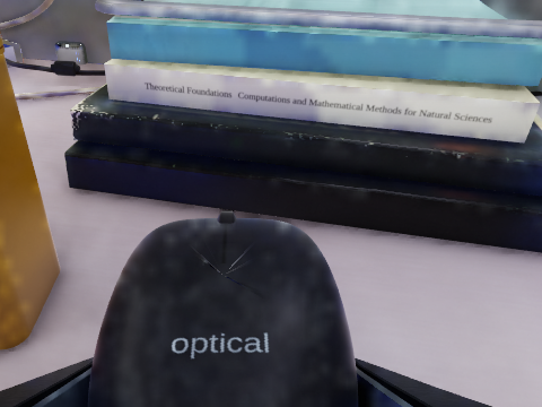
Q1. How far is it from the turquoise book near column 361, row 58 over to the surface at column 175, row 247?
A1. about 188 mm

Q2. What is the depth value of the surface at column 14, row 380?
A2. about 169 mm

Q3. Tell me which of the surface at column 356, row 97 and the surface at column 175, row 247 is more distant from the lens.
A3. the surface at column 356, row 97

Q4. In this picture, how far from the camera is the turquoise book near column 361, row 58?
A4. about 259 mm

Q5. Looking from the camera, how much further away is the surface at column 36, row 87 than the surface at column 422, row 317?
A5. about 225 mm

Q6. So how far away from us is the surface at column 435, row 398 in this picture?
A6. about 80 mm

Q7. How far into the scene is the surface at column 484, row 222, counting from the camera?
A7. about 252 mm

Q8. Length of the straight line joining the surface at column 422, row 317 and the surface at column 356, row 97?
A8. about 123 mm

